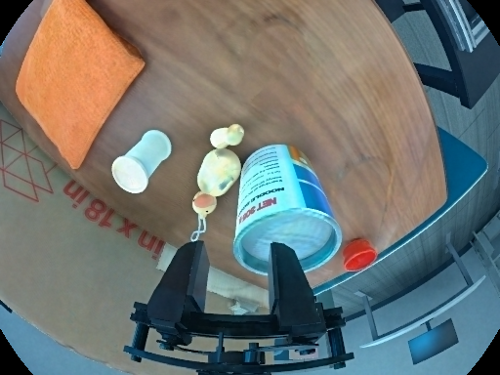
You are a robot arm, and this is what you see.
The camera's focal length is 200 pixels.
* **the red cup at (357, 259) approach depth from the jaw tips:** 70 mm
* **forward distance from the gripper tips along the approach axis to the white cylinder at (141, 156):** 43 mm
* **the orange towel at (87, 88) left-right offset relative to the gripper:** Left: 132 mm
